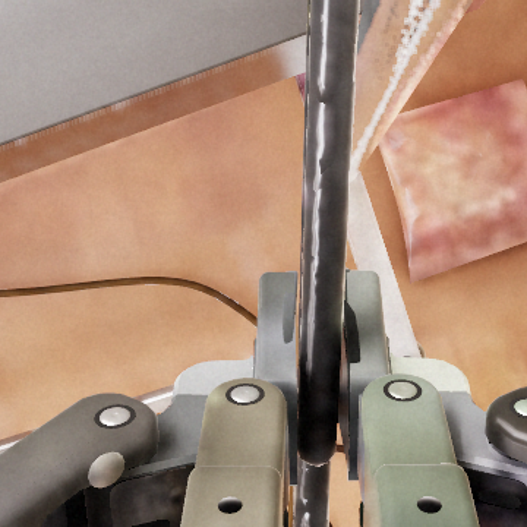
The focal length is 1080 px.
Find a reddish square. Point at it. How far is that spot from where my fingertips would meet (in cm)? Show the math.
Where the fingertips would meet: pixel (316, 318), depth ≈ 20.6 cm
Reddish square: pixel (451, 192), depth ≈ 87.8 cm
Ahead = object depth - fingertip depth = 87.8 - 20.6 = 67.2 cm
Right of the fingertips ≈ 12.1 cm
Down from the fingertips ≈ -6.8 cm
Straight-line distance = √(ahead² + right² + down²) = √(67.2² + 12.1² + (-6.8)²) = 68.6 cm
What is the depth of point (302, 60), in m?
0.529
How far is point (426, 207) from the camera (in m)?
0.881
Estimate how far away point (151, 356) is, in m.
0.923
